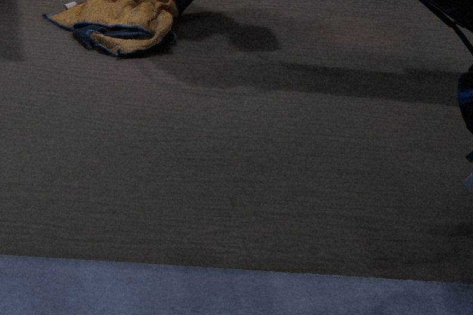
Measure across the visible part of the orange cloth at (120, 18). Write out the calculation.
Physical size ≈ 12.3 cm
Edges: (71, 30), (176, 5)
Apparent size = √((176 − 71)² + (30 − 5)²) = 108 px
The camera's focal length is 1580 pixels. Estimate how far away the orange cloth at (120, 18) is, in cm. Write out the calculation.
Distance = focal length × physical size / apparent size = 1580 × 12.3 / 108 = 179.9 cm
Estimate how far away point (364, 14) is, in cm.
200.0
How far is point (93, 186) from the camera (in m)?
1.46
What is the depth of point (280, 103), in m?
1.70
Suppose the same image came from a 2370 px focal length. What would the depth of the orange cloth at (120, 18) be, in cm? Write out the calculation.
Distance = focal length × physical size / apparent size = 2370 × 12.3 / 108 = 269.9 cm
